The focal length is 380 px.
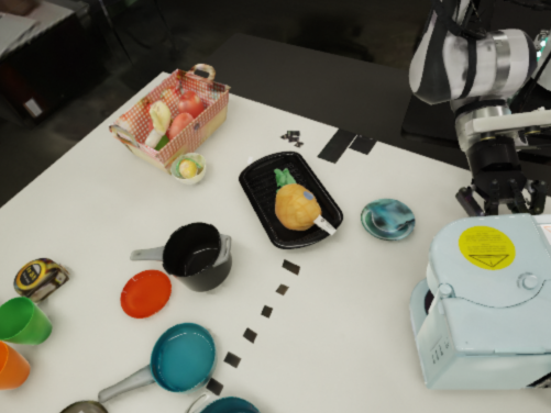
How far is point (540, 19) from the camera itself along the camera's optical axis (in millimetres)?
1041

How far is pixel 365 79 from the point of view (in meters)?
2.258

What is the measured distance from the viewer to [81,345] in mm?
691

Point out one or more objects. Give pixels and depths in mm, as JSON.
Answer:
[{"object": "black pot", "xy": [204, 256], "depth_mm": 764}, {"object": "teal plate", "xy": [382, 220], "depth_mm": 768}, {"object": "tape measure", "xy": [37, 288], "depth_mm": 727}, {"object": "small teal pan", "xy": [174, 358], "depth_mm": 654}, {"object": "light blue breakfast station", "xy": [518, 276], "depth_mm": 460}]

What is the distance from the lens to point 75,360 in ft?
2.215

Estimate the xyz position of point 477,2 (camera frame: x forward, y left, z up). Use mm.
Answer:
(1081, -560, 566)

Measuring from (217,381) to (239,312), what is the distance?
121 millimetres

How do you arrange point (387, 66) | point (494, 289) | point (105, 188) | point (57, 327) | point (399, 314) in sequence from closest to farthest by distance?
point (494, 289)
point (399, 314)
point (57, 327)
point (105, 188)
point (387, 66)

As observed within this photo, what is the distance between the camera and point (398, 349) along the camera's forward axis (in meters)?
0.624

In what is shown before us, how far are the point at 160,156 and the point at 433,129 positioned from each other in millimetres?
615

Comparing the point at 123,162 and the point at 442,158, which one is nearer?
the point at 123,162

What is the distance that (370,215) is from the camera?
0.774 metres

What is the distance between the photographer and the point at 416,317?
611 millimetres

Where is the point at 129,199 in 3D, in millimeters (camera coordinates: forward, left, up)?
(890, 343, 17)

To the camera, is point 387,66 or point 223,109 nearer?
point 223,109

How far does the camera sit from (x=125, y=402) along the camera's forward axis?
623 mm

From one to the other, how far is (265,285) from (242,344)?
11.6 cm

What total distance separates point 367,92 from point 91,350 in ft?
6.399
